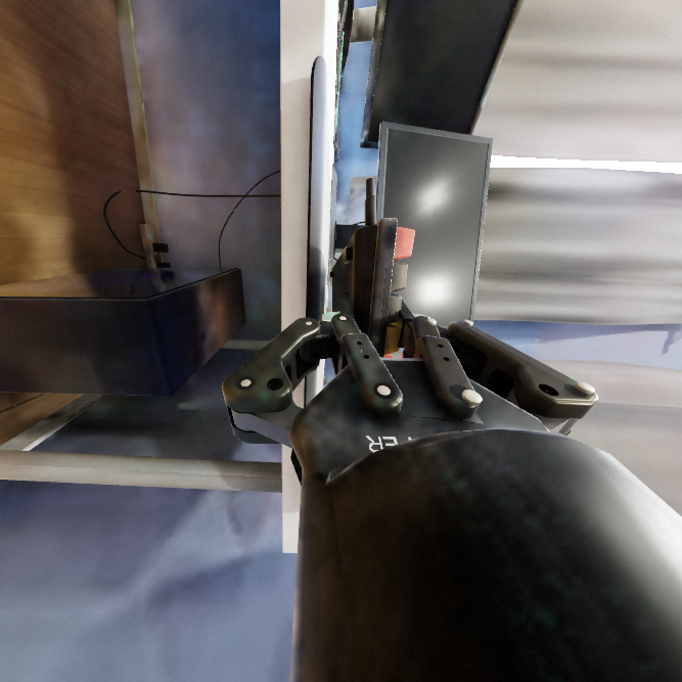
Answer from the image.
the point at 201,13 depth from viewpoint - 66.2 cm
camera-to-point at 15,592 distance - 34.6 cm
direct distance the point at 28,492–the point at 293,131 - 81.7 cm
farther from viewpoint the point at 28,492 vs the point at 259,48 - the point at 259,48
